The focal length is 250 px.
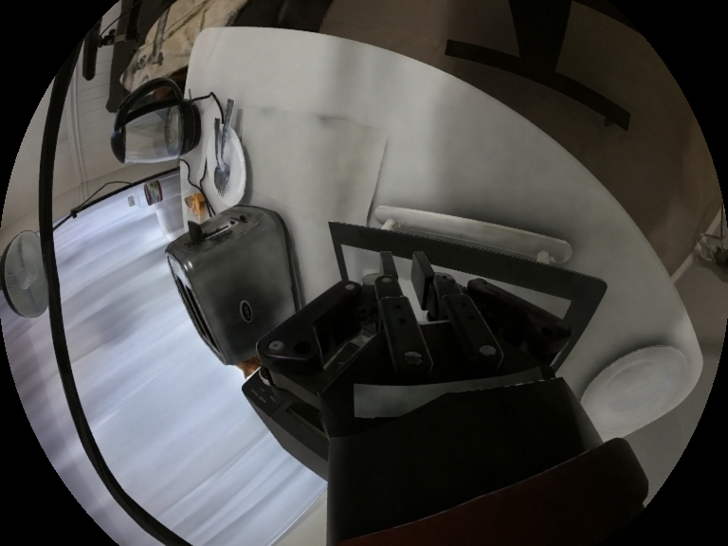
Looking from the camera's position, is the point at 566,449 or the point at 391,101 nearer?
the point at 566,449

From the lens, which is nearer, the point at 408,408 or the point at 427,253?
the point at 408,408

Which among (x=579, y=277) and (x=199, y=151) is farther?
(x=199, y=151)

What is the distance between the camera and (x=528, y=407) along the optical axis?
33 mm

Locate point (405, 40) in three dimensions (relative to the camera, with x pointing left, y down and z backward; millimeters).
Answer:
(-166, -939, -703)

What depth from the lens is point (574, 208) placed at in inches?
6.59

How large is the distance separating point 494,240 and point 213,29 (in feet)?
2.184

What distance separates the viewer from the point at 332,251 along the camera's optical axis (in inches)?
14.44

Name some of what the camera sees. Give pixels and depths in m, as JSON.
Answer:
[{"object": "silver toaster", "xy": [237, 278], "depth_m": 0.334}, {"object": "white plate", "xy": [613, 389], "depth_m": 0.185}, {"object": "clear water bottle", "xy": [165, 186], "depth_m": 0.512}, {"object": "glass kettle", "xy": [159, 137], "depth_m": 0.358}, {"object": "silver fork", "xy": [229, 108], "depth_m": 0.329}]

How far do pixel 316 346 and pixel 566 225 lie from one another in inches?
9.30

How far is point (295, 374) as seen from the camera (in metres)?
0.079

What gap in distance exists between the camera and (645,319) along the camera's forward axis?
146mm

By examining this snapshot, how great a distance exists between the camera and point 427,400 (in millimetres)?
62

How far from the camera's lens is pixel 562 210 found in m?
0.176

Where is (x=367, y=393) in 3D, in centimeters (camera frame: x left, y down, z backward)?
(-0.1, 3.3, -6.3)

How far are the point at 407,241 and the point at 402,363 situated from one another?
0.170 m

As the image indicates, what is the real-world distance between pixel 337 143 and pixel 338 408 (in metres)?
0.293

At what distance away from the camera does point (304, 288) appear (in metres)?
0.449
